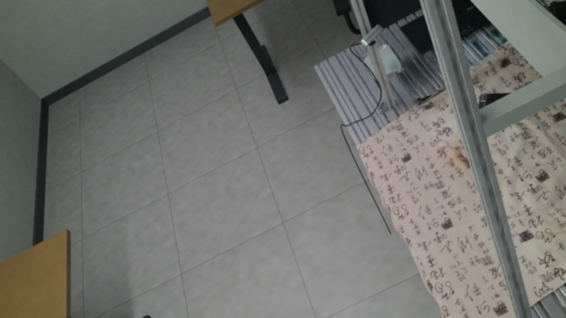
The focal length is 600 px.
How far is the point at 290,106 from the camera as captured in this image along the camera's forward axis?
3.589 meters

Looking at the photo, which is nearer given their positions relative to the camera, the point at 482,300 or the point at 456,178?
the point at 482,300

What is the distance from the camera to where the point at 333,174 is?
3.118 metres

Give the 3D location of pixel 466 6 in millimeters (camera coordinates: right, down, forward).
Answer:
(721, -602, 2357)

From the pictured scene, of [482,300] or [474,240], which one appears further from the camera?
[474,240]

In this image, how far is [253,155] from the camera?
345.4 centimetres

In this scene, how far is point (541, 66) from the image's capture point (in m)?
1.002

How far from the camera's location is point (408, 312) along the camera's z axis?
2487mm

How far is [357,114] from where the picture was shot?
7.418ft

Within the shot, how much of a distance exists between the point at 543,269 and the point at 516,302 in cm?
39.6

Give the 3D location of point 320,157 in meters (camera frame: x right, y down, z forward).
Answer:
(0.205, -0.006, 3.228)

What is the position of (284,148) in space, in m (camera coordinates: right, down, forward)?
(0.006, -0.060, 3.388)

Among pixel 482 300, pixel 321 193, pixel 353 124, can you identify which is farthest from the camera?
pixel 321 193

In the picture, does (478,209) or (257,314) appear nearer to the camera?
(478,209)

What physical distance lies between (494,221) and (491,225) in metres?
0.018

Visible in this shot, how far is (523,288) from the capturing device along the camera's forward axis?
123.1 cm

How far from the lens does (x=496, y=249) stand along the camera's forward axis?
1.141 m

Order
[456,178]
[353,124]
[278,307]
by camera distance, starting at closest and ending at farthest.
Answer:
[456,178], [353,124], [278,307]

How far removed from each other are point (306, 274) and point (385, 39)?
113.1 cm

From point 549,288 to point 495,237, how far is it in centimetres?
61.0

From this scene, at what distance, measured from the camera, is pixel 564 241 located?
5.323 ft

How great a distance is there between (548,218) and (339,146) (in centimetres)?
161.9

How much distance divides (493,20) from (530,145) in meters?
0.854
